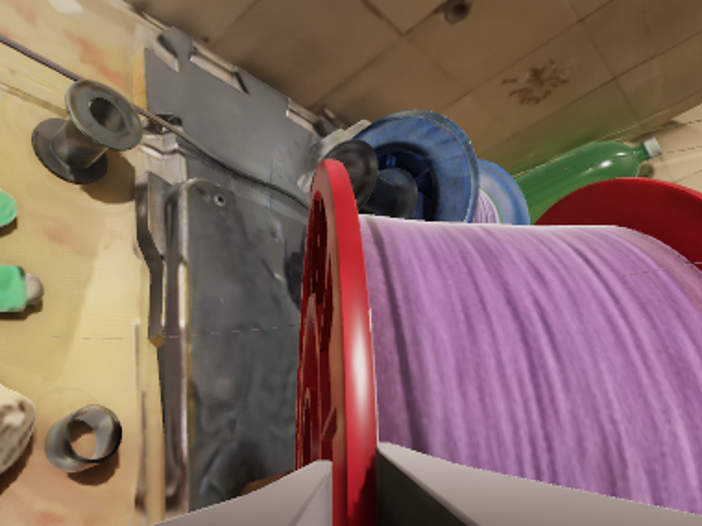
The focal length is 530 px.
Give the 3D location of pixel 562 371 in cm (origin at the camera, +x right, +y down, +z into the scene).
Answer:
(4.3, 2.2, 10.8)

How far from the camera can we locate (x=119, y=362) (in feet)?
1.16

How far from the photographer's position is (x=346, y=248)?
0.10 m

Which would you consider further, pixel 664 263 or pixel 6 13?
pixel 6 13

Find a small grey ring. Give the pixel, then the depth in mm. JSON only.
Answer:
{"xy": [61, 460], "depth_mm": 290}

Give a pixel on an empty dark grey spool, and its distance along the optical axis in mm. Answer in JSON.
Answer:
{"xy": [98, 107], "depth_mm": 373}

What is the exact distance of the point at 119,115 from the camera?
376 millimetres

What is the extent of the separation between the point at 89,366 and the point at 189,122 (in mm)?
238

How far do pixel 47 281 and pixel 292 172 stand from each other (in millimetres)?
292

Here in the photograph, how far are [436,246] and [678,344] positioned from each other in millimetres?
57

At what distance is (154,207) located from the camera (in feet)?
1.33

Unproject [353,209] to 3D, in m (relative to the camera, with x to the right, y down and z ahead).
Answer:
(0.001, -0.011, 0.111)

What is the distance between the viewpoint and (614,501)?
1.40 inches

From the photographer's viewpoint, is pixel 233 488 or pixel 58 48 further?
pixel 58 48

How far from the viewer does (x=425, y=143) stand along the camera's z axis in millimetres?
403

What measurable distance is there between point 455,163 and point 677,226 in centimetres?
24.5

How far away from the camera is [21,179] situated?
352 mm

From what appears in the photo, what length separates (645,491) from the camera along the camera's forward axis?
0.10 m

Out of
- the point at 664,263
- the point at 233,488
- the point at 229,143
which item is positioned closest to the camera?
the point at 664,263
